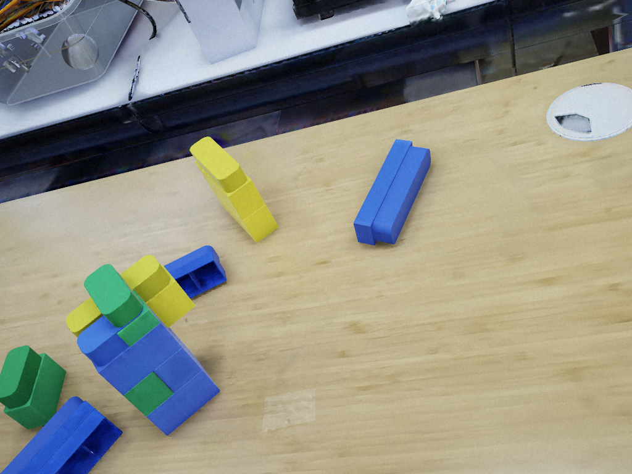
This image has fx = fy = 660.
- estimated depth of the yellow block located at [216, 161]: 0.71 m.
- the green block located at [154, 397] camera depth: 0.58 m.
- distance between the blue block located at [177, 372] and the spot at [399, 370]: 0.20 m.
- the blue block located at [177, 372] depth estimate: 0.59 m.
